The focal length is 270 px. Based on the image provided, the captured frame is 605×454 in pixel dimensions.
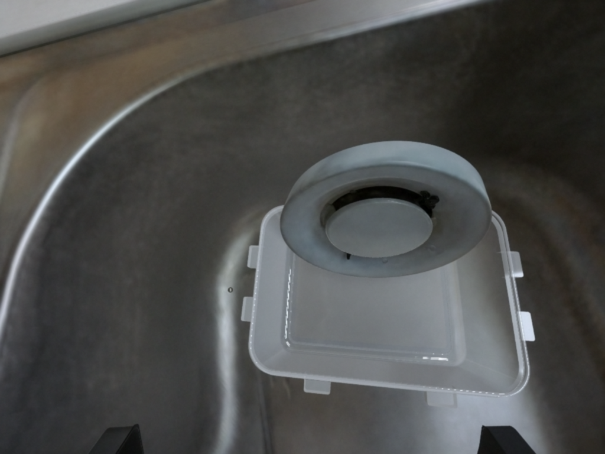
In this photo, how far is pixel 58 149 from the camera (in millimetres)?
136

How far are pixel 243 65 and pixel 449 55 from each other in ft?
0.39

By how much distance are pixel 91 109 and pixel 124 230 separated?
0.235 feet

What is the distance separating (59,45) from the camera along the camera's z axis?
0.14 m

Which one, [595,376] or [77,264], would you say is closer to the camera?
[77,264]

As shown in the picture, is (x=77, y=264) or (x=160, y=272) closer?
(x=77, y=264)

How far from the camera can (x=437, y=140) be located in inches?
8.93

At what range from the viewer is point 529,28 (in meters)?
0.14

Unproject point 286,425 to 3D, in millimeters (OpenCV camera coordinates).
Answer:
(-14, 174, 233)

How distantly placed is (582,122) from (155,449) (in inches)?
14.56

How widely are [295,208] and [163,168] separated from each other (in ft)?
0.30

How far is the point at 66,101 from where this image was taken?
0.14 m

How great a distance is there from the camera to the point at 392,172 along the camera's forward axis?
0.14 metres

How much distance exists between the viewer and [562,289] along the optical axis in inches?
9.10

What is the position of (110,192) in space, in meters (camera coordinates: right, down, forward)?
(-0.113, -0.020, 0.157)

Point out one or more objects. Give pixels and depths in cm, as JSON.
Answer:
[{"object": "round sink drain cover", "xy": [441, 198], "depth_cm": 17.1}]

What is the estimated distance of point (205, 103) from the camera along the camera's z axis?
0.525 feet

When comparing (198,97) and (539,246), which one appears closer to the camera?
(198,97)
